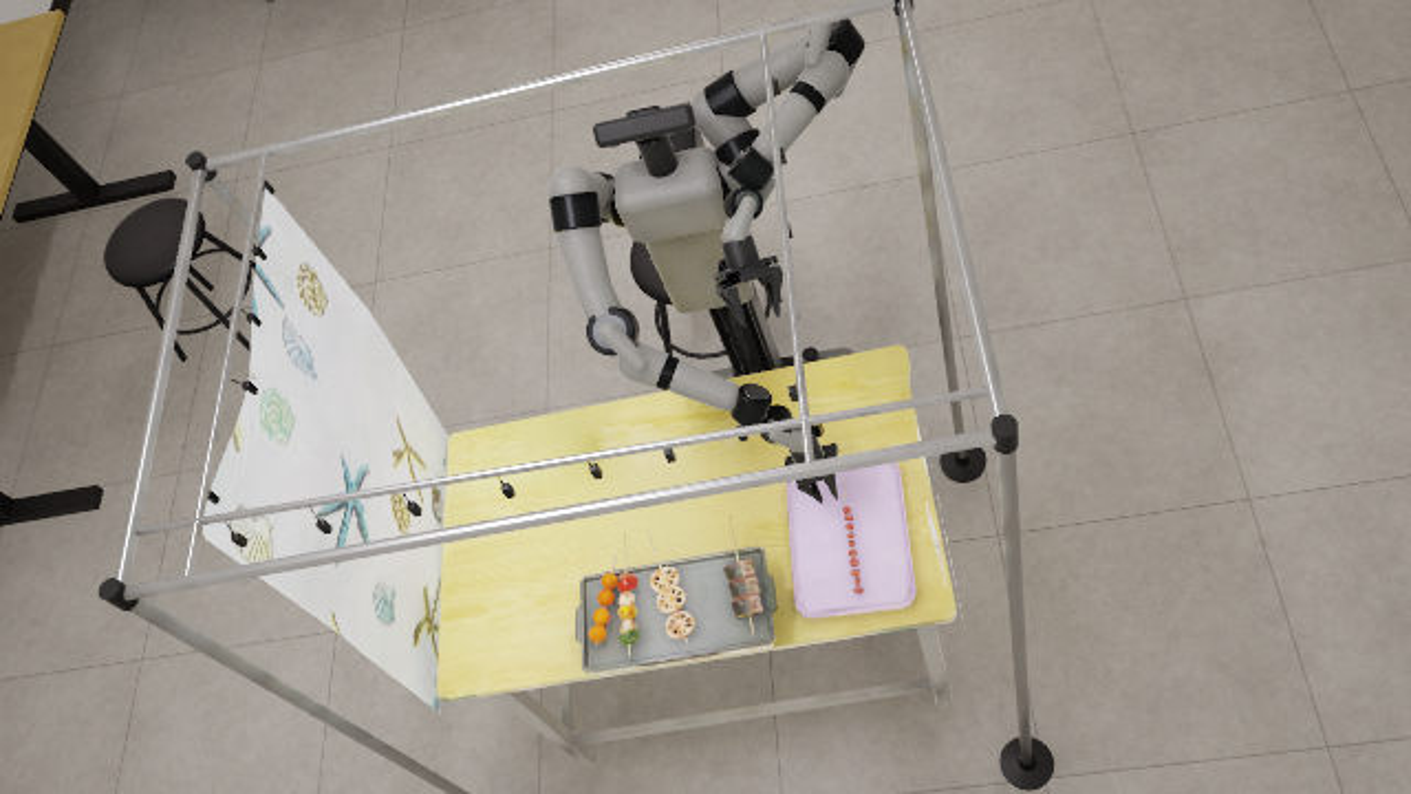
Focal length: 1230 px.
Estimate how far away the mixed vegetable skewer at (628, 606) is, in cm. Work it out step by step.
Actual size ≈ 13.9 cm
Opposite edges: (628, 573), (628, 646)
Size in the image = 646 − 573 = 73 px
Depth = focal length × actual size / size in the image = 1230 × 13.9 / 73 = 234.2 cm
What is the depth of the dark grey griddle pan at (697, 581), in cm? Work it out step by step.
Actual size ≈ 38.6 cm
Opposite edges: (575, 624), (775, 593)
Size in the image = √((775 − 575)² + (624 − 593)²) = 202 px
Depth = focal length × actual size / size in the image = 1230 × 38.6 / 202 = 235.0 cm
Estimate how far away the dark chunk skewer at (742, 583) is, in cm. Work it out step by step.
Actual size ≈ 12.7 cm
Opposite edges: (736, 556), (751, 621)
Size in the image = √((751 − 736)² + (621 − 556)²) = 67 px
Depth = focal length × actual size / size in the image = 1230 × 12.7 / 67 = 233.1 cm
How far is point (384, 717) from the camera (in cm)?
322.5
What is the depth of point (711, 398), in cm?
220.1
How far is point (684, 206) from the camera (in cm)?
223.6
